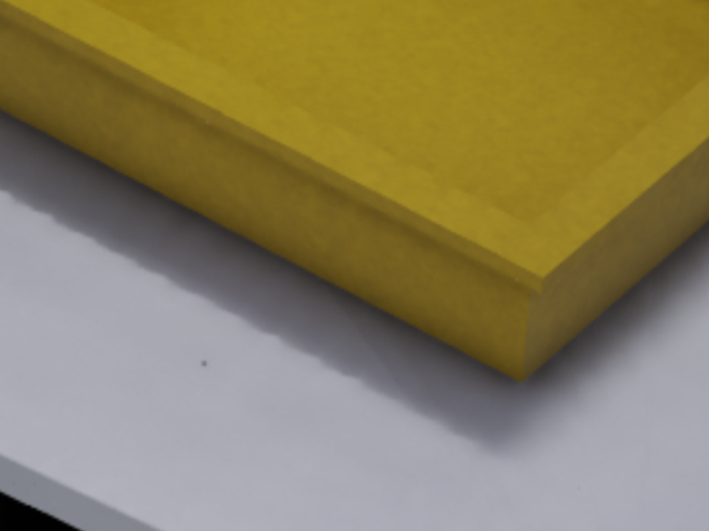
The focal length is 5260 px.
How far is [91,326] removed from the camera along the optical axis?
6.709 ft

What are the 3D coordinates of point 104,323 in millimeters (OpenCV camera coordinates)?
(-97, 23, 2047)

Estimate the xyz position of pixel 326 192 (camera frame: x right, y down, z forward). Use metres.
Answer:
(-0.011, -0.029, 2.044)

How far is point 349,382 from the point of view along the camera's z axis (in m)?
2.03

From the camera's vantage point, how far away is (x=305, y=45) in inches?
85.84

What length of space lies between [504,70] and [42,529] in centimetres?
26.8

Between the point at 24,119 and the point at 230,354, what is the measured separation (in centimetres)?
16.2

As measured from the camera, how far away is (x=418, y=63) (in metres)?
2.17

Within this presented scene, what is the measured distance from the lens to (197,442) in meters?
2.00

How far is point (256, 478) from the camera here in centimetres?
198.3

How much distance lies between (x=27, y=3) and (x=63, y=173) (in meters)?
0.07

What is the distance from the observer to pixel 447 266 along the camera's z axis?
6.636 feet

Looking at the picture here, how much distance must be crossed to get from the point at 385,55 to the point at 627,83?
0.331 feet

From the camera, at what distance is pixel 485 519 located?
1971mm

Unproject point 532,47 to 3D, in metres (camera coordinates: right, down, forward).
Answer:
(0.074, -0.091, 2.187)

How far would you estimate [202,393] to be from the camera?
2018 mm
